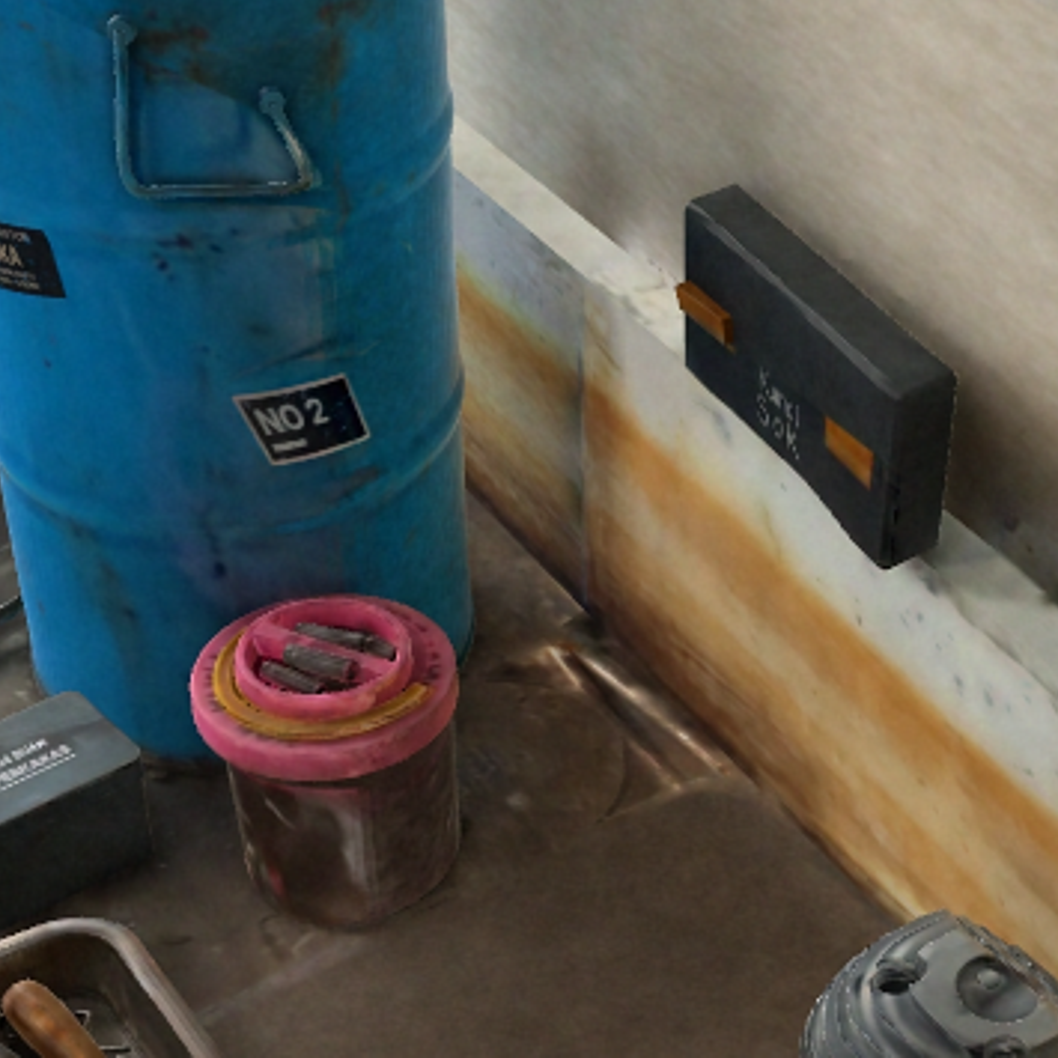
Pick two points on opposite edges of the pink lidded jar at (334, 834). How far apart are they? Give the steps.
True size ~ 12.2 cm
Endpoints: (244, 854), (458, 808)
Size in pixels = sqrt((458 - 244)**2 + (854 - 808)**2) = 219 px
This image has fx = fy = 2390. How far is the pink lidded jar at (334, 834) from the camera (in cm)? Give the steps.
Depth = focal length * true size / size in pixels = 2390 * 12.2 / 219 = 133.1 cm
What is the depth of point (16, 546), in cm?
144.9
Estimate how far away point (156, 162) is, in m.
1.23
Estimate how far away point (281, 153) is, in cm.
124.4
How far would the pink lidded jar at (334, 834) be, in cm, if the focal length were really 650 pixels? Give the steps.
Depth = focal length * true size / size in pixels = 650 * 12.2 / 219 = 36.2 cm
